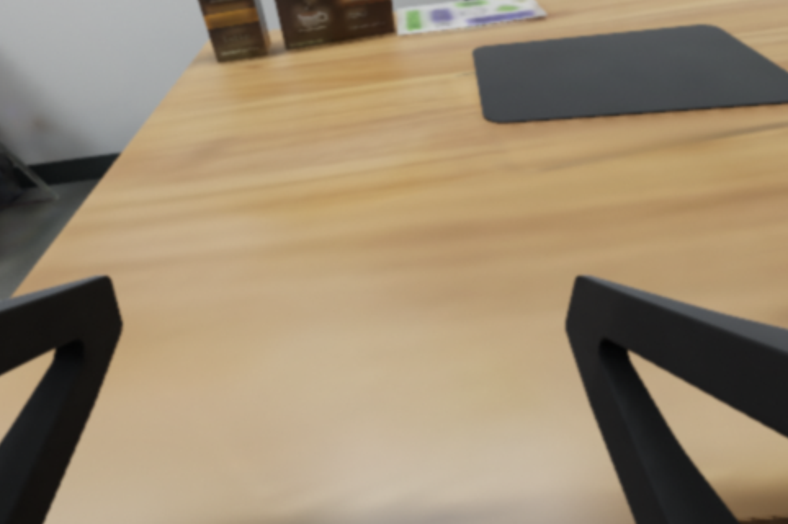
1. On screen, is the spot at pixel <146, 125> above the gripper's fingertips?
yes
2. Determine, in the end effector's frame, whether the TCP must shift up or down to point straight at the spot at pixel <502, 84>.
down
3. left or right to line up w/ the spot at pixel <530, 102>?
right
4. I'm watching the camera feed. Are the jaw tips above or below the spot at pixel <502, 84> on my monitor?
below
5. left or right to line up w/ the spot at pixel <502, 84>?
right
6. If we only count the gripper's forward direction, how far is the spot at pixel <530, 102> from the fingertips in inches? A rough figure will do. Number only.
14
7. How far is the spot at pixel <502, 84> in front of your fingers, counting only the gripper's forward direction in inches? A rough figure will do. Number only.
16
